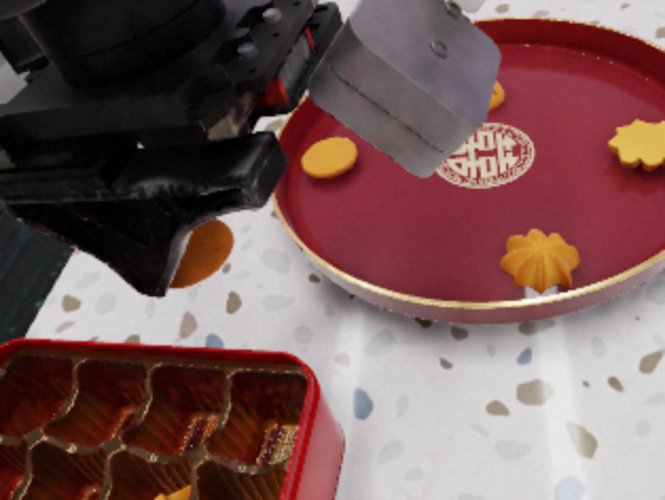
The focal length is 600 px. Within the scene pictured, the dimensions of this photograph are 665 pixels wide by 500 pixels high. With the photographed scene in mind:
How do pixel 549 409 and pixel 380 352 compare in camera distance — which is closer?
pixel 549 409

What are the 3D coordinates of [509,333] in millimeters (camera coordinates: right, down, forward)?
(97, 46, 325)

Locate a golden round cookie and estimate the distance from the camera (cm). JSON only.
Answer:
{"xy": [327, 157], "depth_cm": 44.1}

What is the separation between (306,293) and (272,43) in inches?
8.67

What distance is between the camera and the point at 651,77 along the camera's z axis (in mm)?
431

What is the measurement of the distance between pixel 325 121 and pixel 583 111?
0.655 feet

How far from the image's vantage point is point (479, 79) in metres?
0.15

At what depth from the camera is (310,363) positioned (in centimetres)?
34.3

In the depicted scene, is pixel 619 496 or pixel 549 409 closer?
pixel 619 496

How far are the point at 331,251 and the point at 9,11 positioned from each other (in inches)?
11.14

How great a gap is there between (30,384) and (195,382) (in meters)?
0.10

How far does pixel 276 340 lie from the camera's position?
1.180 feet

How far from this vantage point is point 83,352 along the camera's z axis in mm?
318

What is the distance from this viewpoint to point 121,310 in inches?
15.97

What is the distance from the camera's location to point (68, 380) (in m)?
0.33

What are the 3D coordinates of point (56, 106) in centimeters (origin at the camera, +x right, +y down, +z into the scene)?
(-8.0, -4.2, 17.8)

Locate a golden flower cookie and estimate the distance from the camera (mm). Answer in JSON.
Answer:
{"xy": [634, 147], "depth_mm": 371}

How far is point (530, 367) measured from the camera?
0.31m

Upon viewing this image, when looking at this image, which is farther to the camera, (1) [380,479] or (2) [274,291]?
(2) [274,291]
